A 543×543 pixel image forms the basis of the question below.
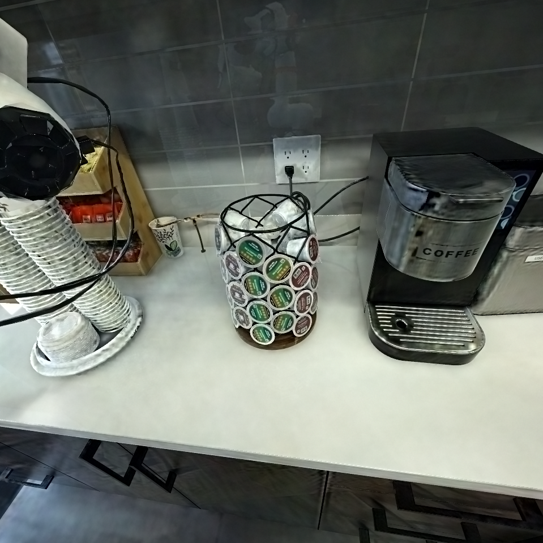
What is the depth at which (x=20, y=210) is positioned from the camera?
40.6cm

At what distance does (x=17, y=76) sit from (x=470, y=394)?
738mm

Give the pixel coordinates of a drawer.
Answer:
(7, 468)

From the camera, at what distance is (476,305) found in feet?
1.797

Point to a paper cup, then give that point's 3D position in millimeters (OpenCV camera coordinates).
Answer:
[169, 236], at (-322, -108, 799)

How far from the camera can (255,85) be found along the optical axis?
60.1 cm

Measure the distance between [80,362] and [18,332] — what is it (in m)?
0.279

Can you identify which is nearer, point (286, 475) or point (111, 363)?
point (286, 475)

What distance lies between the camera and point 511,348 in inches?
19.30

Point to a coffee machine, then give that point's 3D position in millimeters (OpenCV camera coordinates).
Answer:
(482, 182), at (257, -109, 316)

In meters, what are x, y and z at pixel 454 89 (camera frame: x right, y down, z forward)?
(0.393, -0.390, 0.562)

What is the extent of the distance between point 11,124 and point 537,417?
706 mm

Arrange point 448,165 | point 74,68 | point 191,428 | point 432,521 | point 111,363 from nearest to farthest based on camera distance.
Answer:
point 448,165 < point 191,428 < point 111,363 < point 432,521 < point 74,68

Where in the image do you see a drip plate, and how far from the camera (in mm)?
(439, 332), 485 mm

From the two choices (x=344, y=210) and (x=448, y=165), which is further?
(x=344, y=210)

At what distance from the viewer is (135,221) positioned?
739mm

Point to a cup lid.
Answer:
(71,330)

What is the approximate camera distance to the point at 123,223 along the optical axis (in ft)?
2.274

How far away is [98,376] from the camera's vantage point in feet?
1.695

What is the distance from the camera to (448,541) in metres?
0.519

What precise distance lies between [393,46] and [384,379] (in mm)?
660

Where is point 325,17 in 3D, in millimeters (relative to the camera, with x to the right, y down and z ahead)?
(107, -503, 520)
